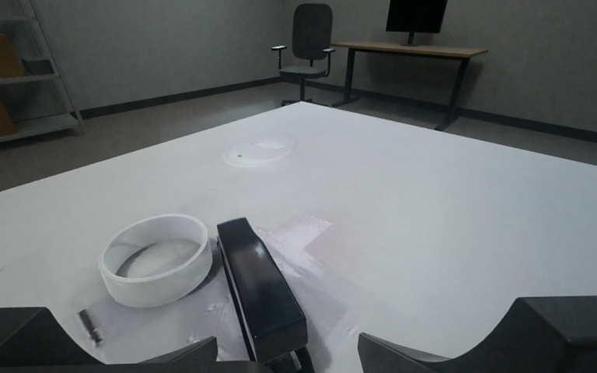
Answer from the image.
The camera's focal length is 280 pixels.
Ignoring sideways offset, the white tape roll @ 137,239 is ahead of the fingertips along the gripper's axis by 15.9 centimetres.
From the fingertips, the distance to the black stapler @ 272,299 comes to 4.1 centimetres.
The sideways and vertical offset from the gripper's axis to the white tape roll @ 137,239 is 16.3 centimetres left and 3.5 centimetres down.
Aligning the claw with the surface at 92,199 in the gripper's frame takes 27.4 centimetres left and 3.1 centimetres down.
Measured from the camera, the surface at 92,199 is 39.0 centimetres away.
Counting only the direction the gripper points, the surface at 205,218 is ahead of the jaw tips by 21.4 centimetres.
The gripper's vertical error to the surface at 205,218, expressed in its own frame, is 4.0 centimetres down.
